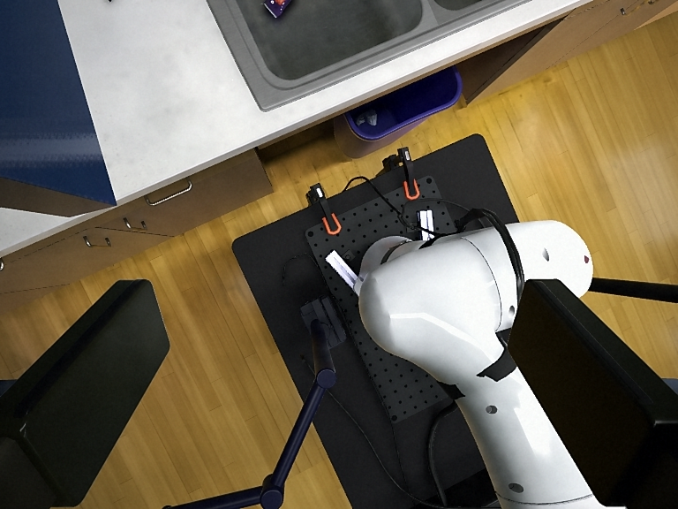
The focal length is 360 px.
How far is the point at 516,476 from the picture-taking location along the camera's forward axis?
0.31m

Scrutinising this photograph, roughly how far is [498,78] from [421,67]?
75.5cm

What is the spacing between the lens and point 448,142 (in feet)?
5.37

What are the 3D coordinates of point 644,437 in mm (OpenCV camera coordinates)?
(42, 25, 49)

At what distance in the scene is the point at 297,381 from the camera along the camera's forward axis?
2.475ft

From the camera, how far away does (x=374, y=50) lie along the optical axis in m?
0.73

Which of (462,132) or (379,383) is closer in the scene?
(379,383)

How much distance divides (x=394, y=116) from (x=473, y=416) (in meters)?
1.48

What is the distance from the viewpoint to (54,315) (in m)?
1.47

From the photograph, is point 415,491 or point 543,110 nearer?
point 415,491

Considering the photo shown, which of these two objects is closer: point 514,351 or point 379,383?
point 514,351

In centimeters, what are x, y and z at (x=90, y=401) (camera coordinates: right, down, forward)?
(-4.3, 2.5, 6.1)

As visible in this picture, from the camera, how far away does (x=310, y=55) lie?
0.84m

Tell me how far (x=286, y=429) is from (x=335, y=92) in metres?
1.41

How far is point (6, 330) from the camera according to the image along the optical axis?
1451 mm

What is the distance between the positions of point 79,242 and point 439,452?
1.03 meters

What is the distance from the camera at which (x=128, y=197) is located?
0.69m
